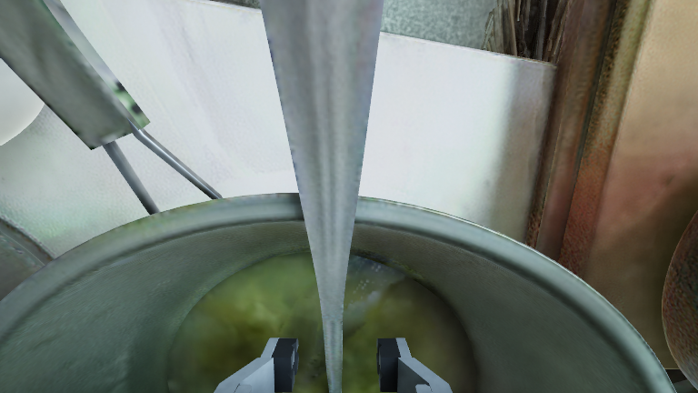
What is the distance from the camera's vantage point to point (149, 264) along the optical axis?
12.7 centimetres

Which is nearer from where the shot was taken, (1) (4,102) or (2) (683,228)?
(1) (4,102)

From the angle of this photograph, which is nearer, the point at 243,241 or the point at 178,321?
the point at 243,241

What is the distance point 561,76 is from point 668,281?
0.132 metres

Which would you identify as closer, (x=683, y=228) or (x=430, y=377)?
(x=430, y=377)

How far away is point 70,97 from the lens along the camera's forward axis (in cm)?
7.2

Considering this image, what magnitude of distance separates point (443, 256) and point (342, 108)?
108mm

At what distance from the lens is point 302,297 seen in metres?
0.171

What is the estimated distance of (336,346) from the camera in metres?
0.135

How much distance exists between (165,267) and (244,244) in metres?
0.039

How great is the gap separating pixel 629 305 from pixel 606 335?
0.115 m

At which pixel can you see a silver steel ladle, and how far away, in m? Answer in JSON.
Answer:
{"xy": [331, 45], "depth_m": 0.055}

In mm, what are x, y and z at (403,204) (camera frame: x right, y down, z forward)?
(18, 2, 87)

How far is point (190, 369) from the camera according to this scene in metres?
0.190

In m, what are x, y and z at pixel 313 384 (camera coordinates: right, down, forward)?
(-0.025, 0.131, 0.189)

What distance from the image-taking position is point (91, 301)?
0.123 metres

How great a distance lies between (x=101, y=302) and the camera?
0.130 meters

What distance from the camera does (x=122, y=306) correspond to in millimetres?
143
